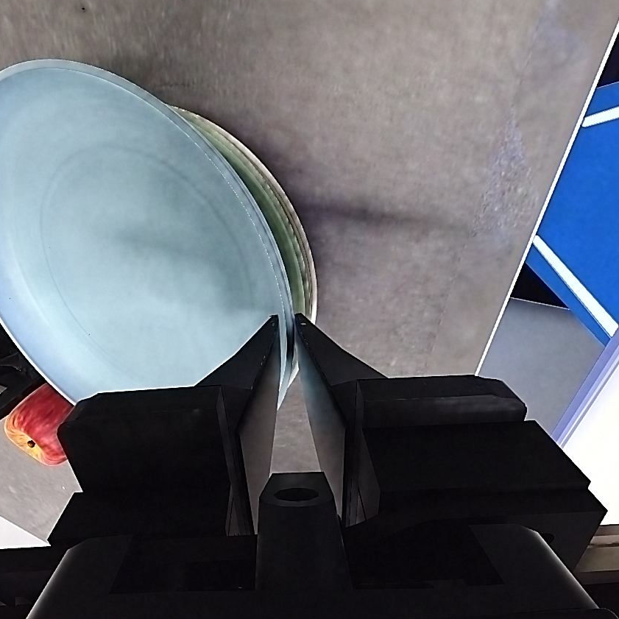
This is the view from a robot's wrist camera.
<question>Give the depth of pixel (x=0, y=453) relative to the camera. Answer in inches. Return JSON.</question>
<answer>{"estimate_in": 18.3}</answer>
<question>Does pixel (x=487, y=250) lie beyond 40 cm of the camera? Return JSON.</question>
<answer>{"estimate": false}</answer>
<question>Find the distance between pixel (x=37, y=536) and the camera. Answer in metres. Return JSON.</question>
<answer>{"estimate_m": 0.570}</answer>
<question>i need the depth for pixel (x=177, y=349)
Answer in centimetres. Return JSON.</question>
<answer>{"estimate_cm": 18.2}</answer>
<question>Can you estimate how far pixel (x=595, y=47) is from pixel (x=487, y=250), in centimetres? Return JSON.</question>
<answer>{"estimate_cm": 8.4}</answer>
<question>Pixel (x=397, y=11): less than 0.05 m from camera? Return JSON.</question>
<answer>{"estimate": false}</answer>
